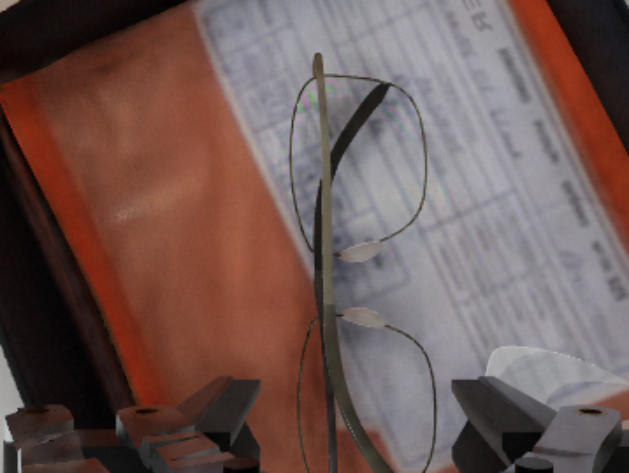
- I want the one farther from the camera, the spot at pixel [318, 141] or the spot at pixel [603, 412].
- The spot at pixel [318, 141].
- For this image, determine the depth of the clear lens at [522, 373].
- 7.7 in.
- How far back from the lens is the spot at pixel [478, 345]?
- 7.8 in.
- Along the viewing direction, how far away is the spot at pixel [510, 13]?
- 7.8 in.
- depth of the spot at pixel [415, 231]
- 8.0 in.
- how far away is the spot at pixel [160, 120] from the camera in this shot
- 8.2 in.
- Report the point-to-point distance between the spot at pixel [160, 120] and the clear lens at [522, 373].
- 5.4 in.
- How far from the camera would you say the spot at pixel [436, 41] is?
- 8.0 in.
